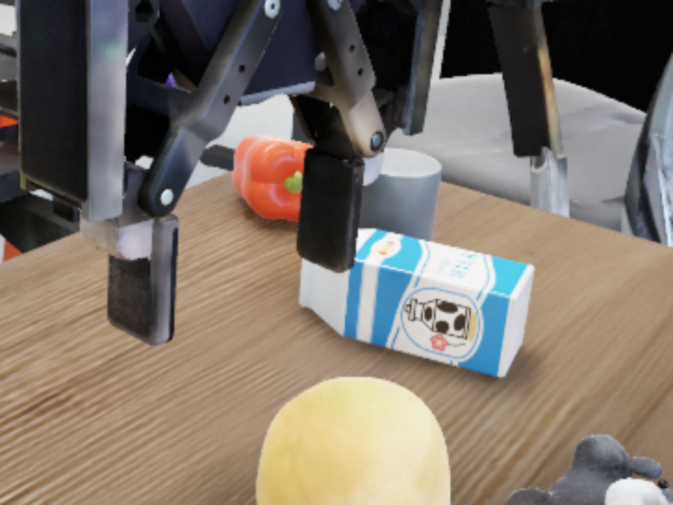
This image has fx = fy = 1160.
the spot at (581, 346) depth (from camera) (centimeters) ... 55
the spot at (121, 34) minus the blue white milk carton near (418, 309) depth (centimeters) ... -25
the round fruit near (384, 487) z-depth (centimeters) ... 35
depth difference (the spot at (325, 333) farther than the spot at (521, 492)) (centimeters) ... 14
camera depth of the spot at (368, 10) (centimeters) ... 37
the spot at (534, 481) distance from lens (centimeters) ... 45
